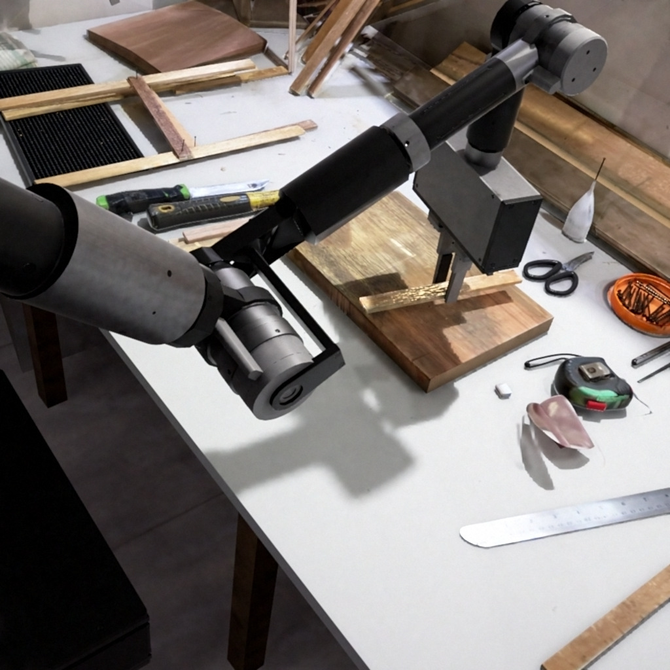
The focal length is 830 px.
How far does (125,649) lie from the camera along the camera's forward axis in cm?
108.5

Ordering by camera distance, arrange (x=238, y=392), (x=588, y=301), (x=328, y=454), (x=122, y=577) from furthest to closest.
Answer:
(x=122, y=577)
(x=588, y=301)
(x=328, y=454)
(x=238, y=392)

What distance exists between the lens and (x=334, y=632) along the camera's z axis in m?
0.69

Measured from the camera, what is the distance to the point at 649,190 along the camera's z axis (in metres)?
1.11

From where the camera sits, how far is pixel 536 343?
3.144 ft

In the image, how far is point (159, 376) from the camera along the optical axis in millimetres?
849

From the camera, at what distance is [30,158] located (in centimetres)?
108.3

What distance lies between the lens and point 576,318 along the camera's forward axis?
1.00 metres

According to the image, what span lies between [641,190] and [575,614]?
621mm

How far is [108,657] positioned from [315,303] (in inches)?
21.14

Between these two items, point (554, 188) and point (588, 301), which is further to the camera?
point (554, 188)

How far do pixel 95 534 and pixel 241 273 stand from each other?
0.66 metres

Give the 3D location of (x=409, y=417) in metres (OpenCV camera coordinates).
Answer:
(0.076, 0.084, 0.851)

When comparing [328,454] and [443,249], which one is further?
[443,249]

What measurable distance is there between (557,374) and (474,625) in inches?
12.19

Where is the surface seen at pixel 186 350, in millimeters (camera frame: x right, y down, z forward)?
(-157, 16, 881)

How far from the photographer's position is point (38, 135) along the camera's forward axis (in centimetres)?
113.7
